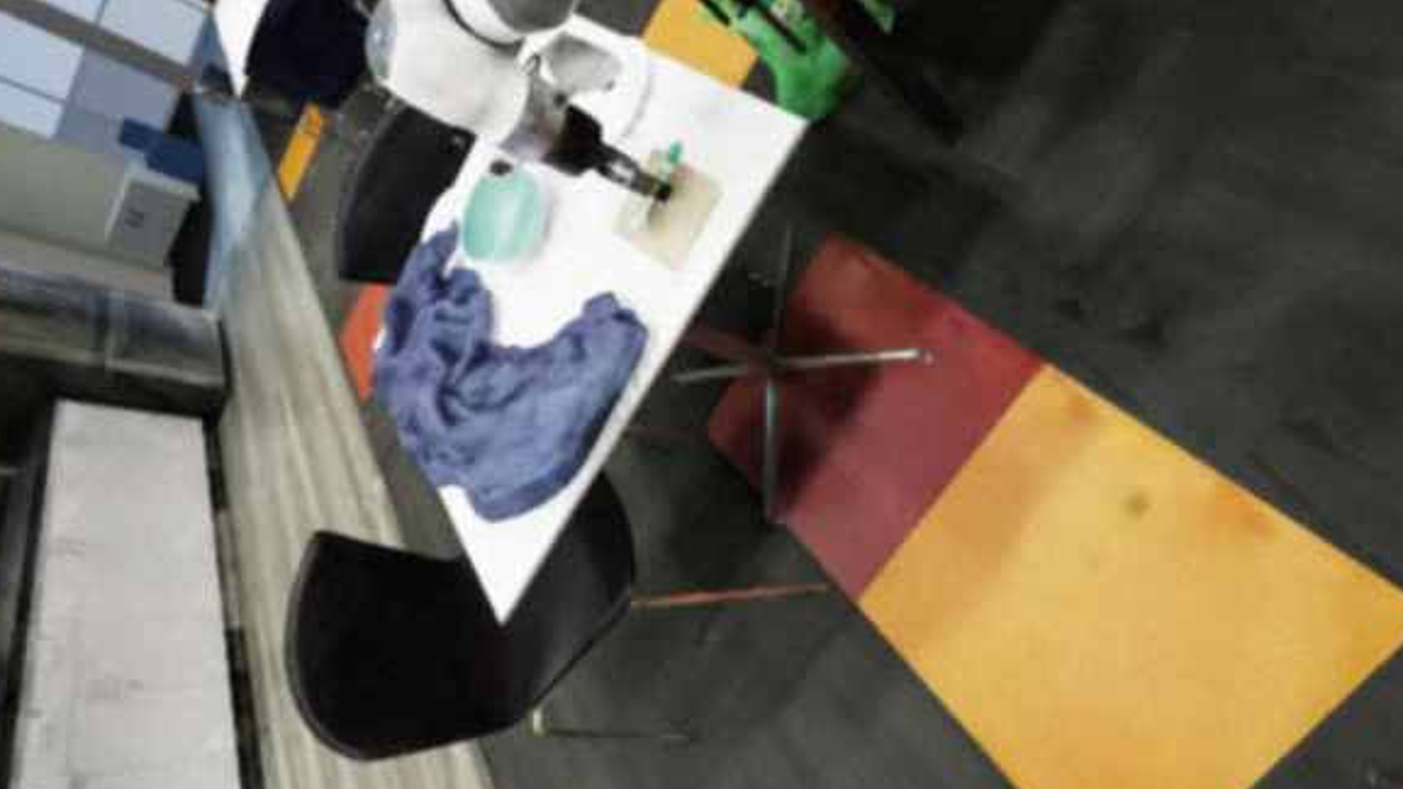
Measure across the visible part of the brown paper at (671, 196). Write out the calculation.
Actual size ~ 11.6 cm
Opposite edges: (645, 244), (689, 165)
Apparent size = sqrt((689 - 645)**2 + (244 - 165)**2) = 90 px
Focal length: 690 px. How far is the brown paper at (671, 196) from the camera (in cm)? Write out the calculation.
Distance = focal length * actual size / apparent size = 690 * 11.6 / 90 = 88.9 cm
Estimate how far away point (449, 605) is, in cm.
137.8
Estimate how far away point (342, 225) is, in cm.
150.9
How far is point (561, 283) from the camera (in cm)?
101.9
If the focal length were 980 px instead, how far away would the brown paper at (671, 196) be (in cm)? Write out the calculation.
Distance = focal length * actual size / apparent size = 980 * 11.6 / 90 = 126.3 cm
